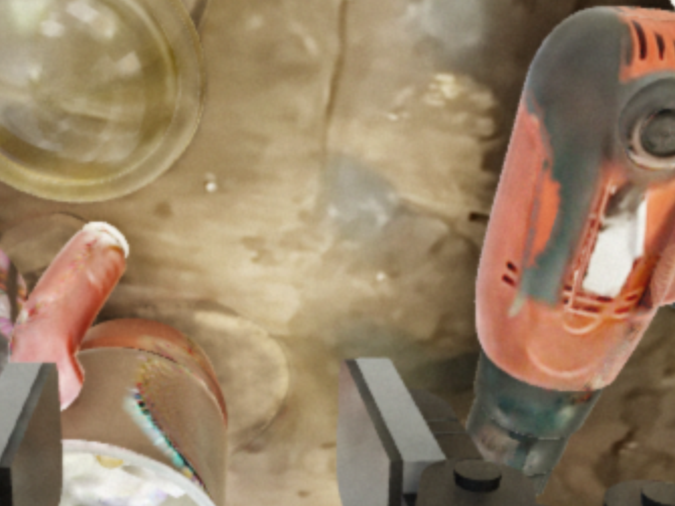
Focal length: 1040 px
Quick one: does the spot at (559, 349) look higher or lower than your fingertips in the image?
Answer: higher
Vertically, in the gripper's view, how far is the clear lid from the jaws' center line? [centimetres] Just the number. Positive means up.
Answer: +2.7
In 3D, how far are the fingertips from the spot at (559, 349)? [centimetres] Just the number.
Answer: 25.8
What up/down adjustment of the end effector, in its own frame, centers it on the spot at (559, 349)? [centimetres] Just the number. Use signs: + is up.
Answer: -6.6
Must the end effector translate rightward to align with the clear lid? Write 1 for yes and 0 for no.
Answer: 0
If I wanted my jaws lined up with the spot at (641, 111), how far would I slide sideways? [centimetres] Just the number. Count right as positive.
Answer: +13.8
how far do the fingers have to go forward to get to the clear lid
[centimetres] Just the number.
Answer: 24.8
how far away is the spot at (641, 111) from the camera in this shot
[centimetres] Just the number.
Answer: 32.3
